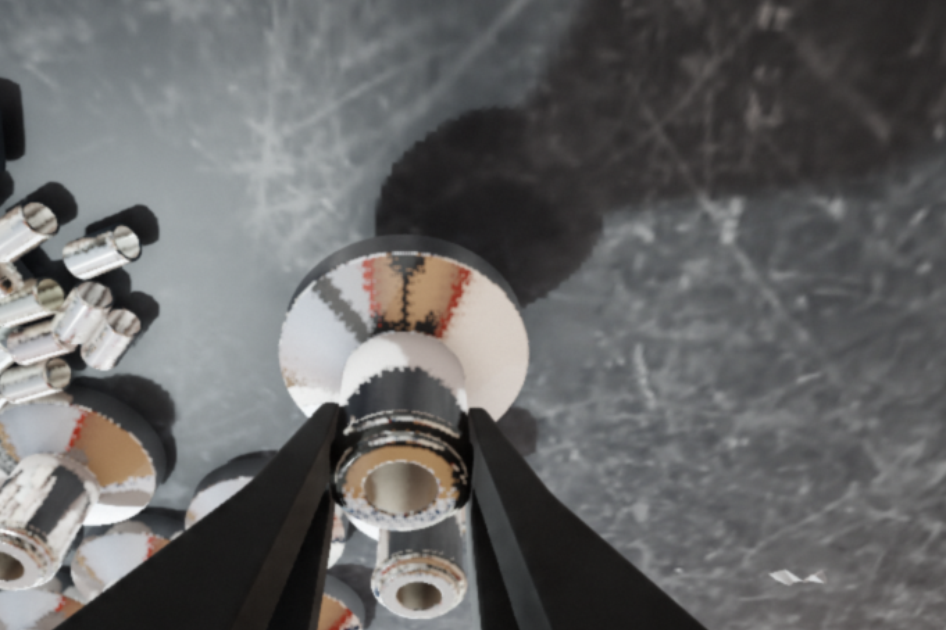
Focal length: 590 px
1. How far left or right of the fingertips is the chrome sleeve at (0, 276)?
10.9 cm left
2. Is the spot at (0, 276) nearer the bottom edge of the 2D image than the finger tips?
No
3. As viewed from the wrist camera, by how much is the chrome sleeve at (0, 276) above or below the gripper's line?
0.6 cm up
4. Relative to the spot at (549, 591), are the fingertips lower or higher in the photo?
Higher
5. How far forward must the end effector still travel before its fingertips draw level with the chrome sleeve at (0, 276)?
About 5.0 cm
